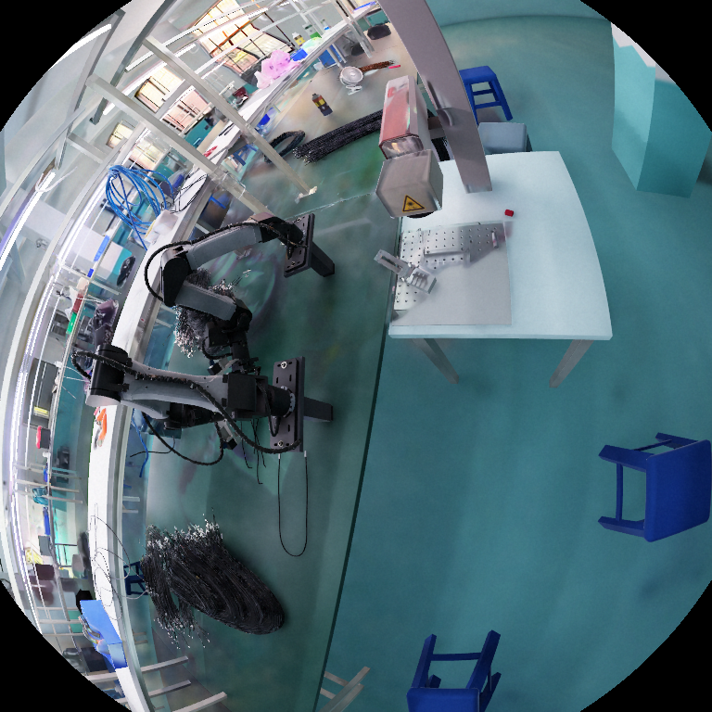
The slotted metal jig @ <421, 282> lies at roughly 0.741 m from the camera.
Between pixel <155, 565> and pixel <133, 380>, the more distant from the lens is pixel <155, 565>.
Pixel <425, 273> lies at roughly 0.743 m from the camera.
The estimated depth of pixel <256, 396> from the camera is 0.557 m.
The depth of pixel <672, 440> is 0.609 m.
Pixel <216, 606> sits 0.520 m from the camera.
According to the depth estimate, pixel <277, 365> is 0.654 m from the camera.
